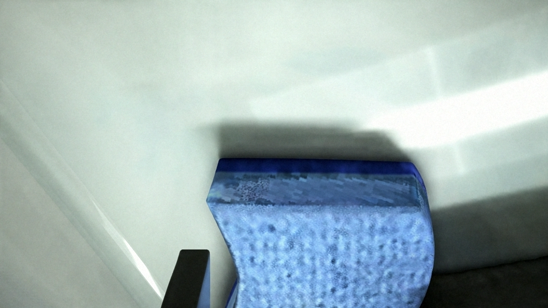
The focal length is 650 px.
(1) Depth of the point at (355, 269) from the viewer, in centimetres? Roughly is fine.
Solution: 20
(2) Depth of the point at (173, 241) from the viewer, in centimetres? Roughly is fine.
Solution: 23
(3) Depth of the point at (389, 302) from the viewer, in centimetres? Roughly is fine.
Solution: 21
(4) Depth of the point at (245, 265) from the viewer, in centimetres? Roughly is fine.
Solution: 20
